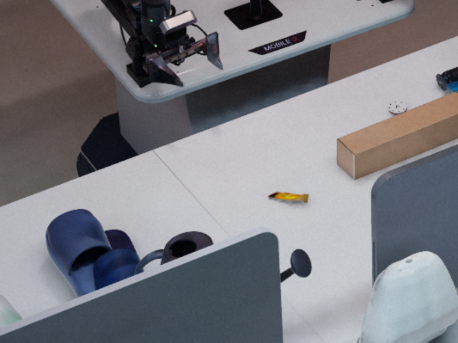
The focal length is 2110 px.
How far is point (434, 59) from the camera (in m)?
4.570
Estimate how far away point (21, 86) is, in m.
5.800
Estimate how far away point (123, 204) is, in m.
4.198
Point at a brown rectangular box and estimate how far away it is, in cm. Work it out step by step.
Location: (430, 124)
Endpoints: (397, 115), (413, 156)
Span in pixels = sqrt((413 - 397)**2 + (156 - 115)**2) = 44 px
Actual span ~ 9.0 cm
Distance from the camera = focal length * actual span / span in pixels = 2110 * 9.0 / 44 = 431.6 cm
